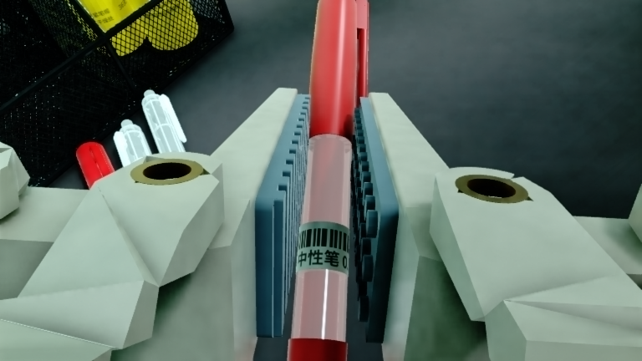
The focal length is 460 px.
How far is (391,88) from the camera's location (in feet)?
0.780

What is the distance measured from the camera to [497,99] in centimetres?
22.6

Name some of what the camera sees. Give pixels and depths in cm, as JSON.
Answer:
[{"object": "translucent pen", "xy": [165, 139], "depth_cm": 21.7}, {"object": "black mesh pen holder", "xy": [48, 34], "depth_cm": 26.1}]

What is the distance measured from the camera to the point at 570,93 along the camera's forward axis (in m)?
0.223

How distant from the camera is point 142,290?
0.98 inches

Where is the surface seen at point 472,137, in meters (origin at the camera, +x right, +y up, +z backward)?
(0.071, 0.020, -0.214)

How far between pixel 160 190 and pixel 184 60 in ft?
0.807

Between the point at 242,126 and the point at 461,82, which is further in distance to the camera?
the point at 461,82

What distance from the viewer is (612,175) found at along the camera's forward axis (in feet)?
0.637

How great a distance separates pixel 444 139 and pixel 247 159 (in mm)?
172

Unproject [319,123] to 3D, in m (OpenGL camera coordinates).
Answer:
(0.000, 0.013, -0.100)

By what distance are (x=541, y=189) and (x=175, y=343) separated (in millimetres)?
35

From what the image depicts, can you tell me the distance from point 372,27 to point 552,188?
13.8cm

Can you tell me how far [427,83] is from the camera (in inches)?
9.33

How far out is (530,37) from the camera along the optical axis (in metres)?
0.250

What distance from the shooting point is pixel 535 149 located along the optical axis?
0.206 meters

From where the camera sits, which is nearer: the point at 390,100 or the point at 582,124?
the point at 390,100
